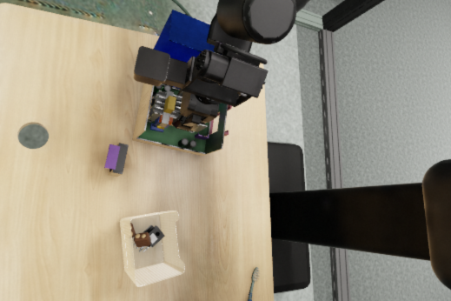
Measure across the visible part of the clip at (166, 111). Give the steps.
Real size ≈ 7.4 cm
Endpoints: (162, 128), (172, 92)
Size in pixels = √((172 - 162)² + (128 - 92)²) = 37 px
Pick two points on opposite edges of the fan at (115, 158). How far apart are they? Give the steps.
Real size ≈ 6.2 cm
Endpoints: (112, 175), (119, 142)
Size in pixels = √((119 - 112)² + (175 - 142)²) = 34 px
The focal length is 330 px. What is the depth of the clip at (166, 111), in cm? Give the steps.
Distance from the camera = focal length · real size / size in pixels = 330 · 7.4 / 37 = 66.0 cm
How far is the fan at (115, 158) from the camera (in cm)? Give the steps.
Distance from the camera = focal length · real size / size in pixels = 330 · 6.2 / 34 = 60.2 cm
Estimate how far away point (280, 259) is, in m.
1.228
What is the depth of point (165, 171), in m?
0.704
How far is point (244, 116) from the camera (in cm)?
82.2
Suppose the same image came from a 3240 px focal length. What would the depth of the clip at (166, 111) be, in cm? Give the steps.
Distance from the camera = focal length · real size / size in pixels = 3240 · 7.4 / 37 = 648.0 cm
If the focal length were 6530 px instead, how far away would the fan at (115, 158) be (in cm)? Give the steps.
Distance from the camera = focal length · real size / size in pixels = 6530 · 6.2 / 34 = 1190.8 cm
